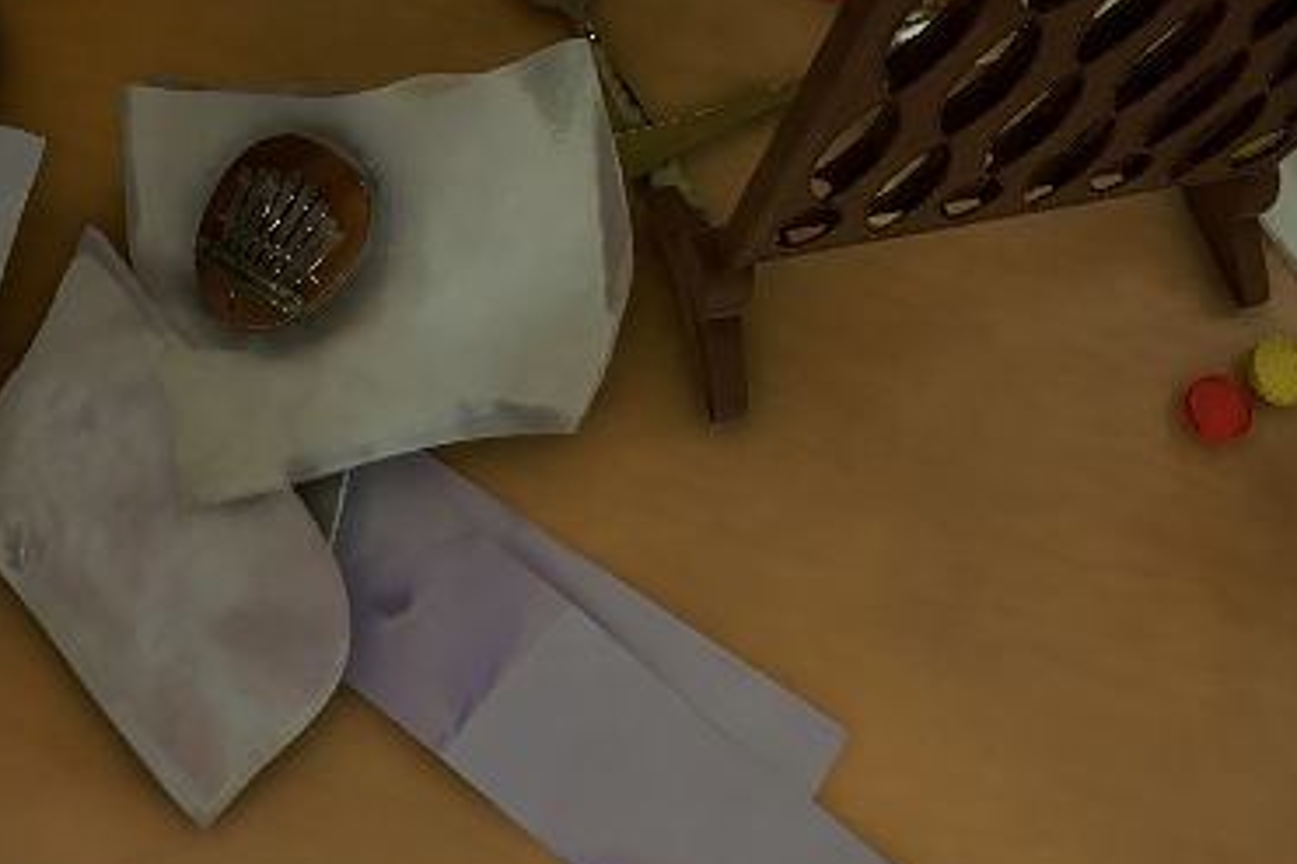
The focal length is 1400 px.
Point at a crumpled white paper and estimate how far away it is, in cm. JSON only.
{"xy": [505, 204], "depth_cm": 50.3}
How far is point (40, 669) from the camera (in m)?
0.467
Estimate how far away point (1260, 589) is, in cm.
60.2
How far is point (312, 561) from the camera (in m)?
0.472
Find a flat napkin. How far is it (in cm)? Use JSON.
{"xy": [89, 533], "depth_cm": 46.1}
